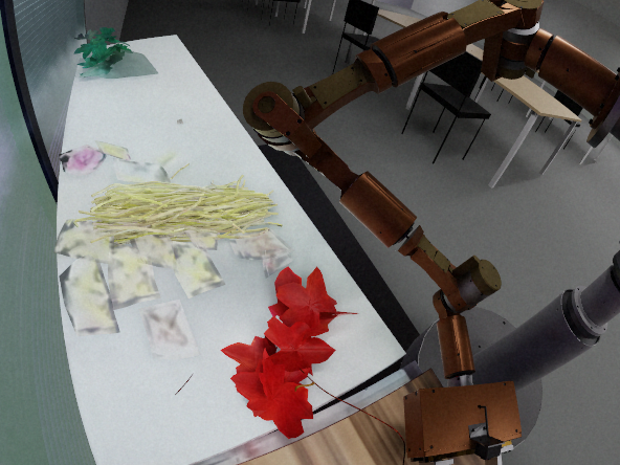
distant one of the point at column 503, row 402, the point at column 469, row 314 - the point at column 469, row 314
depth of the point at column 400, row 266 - 157.1 centimeters
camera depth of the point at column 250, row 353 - 41.4 centimeters
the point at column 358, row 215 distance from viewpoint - 42.7 centimeters
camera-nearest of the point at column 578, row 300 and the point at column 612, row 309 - the point at column 612, row 309
